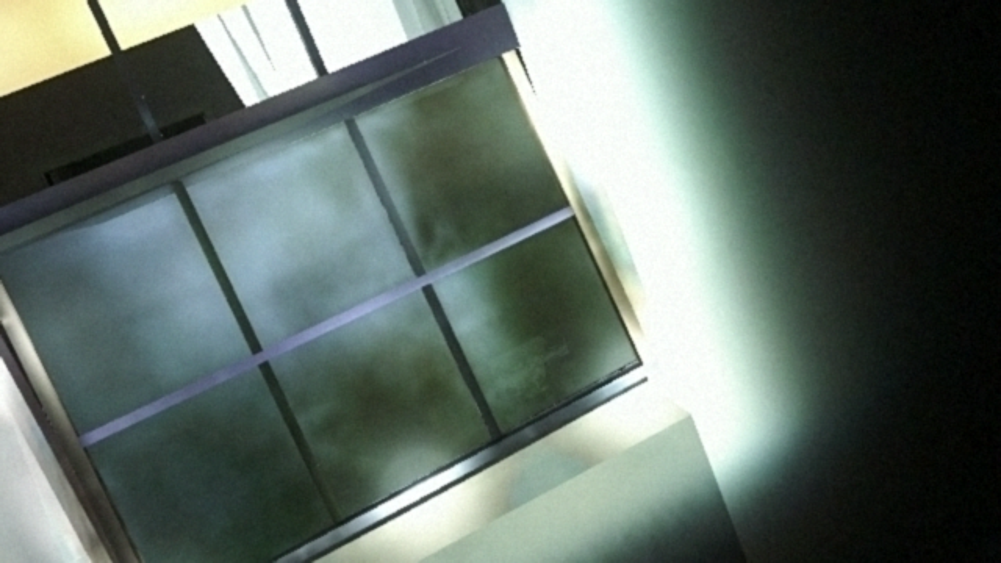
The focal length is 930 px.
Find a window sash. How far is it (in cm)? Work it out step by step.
Pixel: (402, 235)
Edge pixels: (59, 440), (583, 199)
Apparent size = √((583 - 59)² + (440 - 199)²) = 577 px
Real size ≈ 119.7 cm
Depth = focal length · real size / apparent size = 930 · 119.7 / 577 = 192.9 cm
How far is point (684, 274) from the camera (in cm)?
219.4
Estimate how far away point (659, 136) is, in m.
2.146
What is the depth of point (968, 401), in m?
2.479
